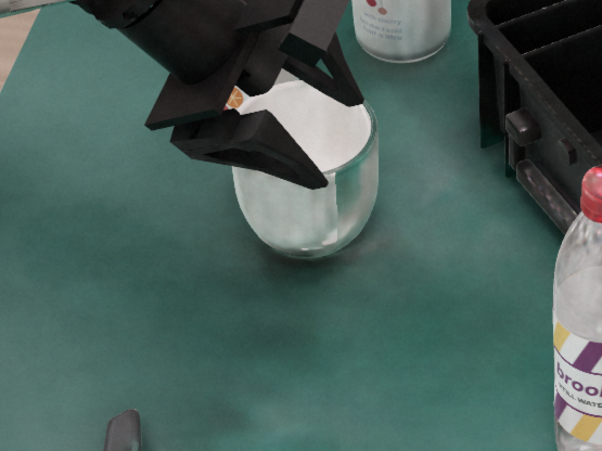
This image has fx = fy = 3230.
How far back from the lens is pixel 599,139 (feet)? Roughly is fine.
7ft.
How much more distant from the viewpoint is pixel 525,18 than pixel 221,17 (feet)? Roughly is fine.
1ft.
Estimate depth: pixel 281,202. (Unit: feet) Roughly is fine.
7ft.
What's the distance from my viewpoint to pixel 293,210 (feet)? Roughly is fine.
7ft.
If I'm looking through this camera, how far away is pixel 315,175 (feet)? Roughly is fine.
6ft.
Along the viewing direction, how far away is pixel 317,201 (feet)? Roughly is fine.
7ft.
